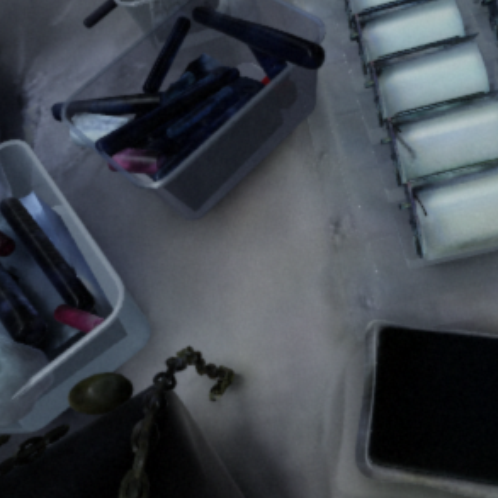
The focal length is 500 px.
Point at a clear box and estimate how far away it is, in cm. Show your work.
Position in the image: (148, 102)
Edges: (117, 171), (292, 5)
Apparent size = sqrt((292 - 117)^2 + (171 - 5)^2) = 241 px
Actual size: about 15.9 cm
Distance from the camera = focal length * actual size / apparent size = 500 * 15.9 / 241 = 33.0 cm
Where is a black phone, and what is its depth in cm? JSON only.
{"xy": [441, 390], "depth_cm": 25.1}
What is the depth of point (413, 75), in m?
0.327
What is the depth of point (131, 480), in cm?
15.5
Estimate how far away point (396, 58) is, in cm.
33.3
